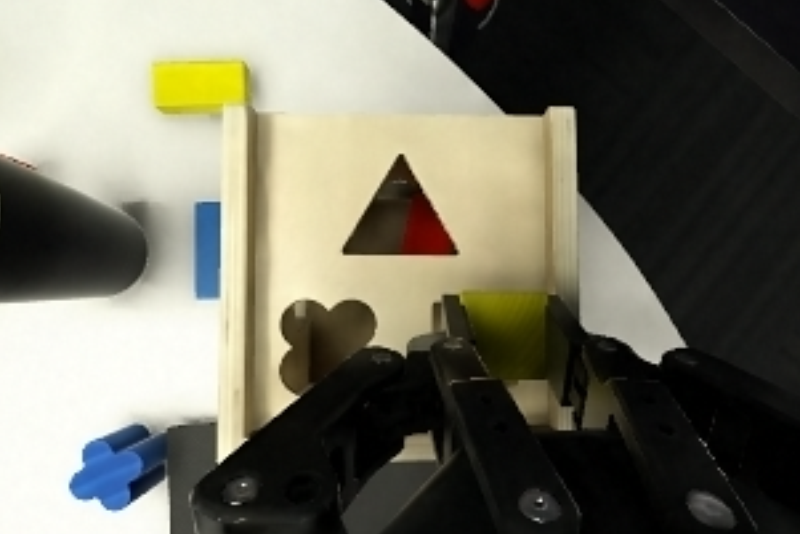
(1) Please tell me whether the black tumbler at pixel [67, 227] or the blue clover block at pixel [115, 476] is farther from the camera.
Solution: the blue clover block
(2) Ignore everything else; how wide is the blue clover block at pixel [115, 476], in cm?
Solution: approx. 5.1 cm
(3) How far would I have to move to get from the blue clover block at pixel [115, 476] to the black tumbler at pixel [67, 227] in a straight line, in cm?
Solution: approx. 14.4 cm
